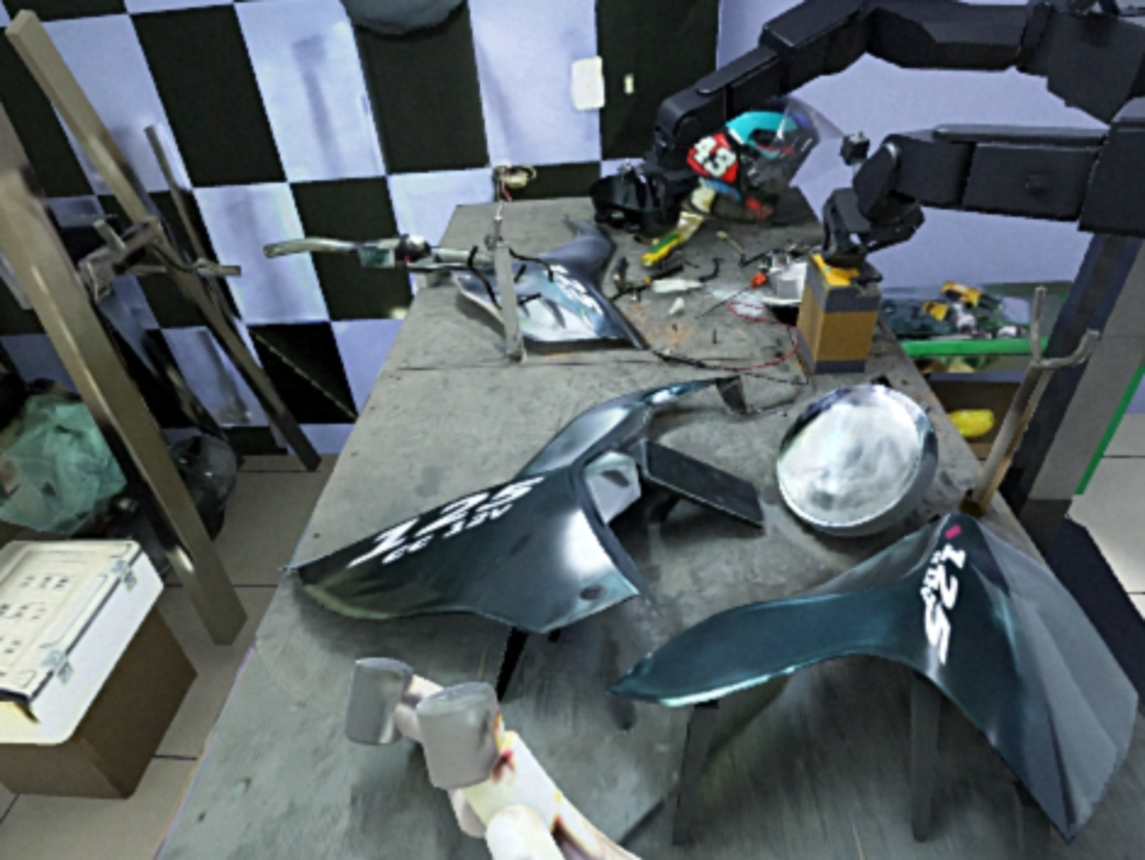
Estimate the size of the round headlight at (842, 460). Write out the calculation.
Actual span ~ 16.2 cm
Edges: (777, 460), (937, 460)
Span in pixels = 937 - 777 = 160 px
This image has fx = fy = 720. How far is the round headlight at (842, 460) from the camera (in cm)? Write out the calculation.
Distance = focal length * actual span / span in pixels = 720 * 16.2 / 160 = 72.9 cm
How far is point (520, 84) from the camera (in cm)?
187.7
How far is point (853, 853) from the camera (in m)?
0.52
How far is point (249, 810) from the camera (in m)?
0.59
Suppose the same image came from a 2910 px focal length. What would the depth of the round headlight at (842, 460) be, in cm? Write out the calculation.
Distance = focal length * actual span / span in pixels = 2910 * 16.2 / 160 = 294.6 cm
